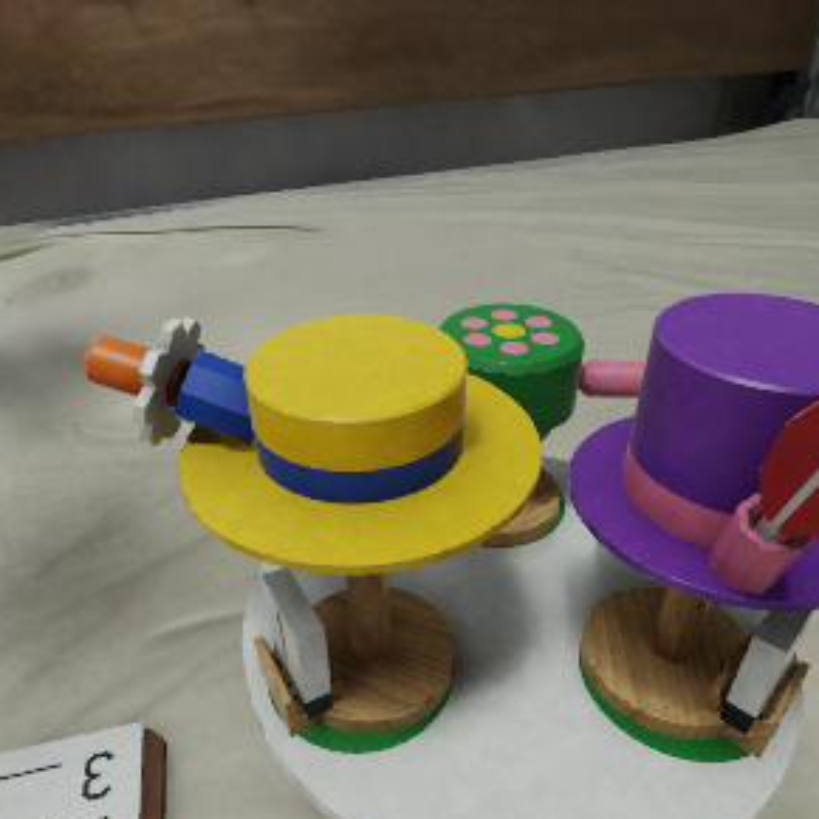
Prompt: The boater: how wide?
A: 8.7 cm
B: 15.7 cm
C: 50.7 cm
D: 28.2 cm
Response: A

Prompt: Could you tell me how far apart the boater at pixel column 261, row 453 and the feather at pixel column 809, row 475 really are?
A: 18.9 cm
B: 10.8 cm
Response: B

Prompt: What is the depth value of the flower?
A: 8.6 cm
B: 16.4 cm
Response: B

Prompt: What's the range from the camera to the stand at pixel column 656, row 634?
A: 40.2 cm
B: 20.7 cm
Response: B

